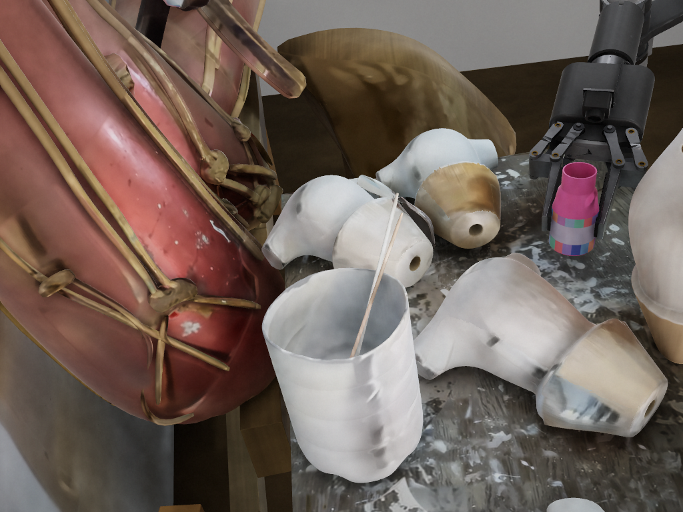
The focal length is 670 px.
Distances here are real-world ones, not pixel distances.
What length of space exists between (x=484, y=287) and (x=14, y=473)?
1.814 feet

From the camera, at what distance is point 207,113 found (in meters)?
0.890

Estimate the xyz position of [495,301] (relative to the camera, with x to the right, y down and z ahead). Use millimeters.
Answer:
(118, 35, 509)

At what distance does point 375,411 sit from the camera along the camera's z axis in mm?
434

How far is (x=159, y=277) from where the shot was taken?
2.080ft

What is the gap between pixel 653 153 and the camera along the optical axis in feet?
7.005

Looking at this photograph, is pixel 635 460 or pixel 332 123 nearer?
pixel 635 460

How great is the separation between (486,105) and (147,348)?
821 mm

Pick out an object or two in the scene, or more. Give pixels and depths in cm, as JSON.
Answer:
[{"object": "wooden stick", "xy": [355, 349], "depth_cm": 46.0}, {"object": "pink paint bottle", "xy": [565, 236], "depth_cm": 59.5}, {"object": "skewer", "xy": [391, 217], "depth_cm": 46.2}]

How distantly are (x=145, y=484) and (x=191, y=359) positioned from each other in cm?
63.5

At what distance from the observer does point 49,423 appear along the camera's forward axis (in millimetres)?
851

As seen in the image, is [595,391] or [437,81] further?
[437,81]

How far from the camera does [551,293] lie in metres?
0.517

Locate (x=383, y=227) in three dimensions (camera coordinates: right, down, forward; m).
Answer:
(0.039, -0.027, 0.616)

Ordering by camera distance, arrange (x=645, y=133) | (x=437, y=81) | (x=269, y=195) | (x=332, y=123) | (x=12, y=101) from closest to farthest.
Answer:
1. (x=12, y=101)
2. (x=269, y=195)
3. (x=437, y=81)
4. (x=332, y=123)
5. (x=645, y=133)

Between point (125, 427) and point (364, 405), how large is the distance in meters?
0.862

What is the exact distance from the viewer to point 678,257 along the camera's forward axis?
456mm

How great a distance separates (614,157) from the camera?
0.616 meters
